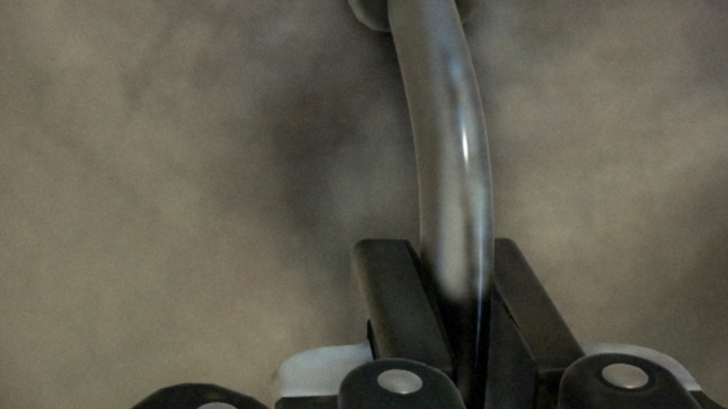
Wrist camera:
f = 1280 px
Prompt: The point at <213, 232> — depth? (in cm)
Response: 19.0 cm

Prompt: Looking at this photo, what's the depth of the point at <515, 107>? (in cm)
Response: 18.9 cm

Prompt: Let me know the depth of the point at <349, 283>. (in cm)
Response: 19.6 cm

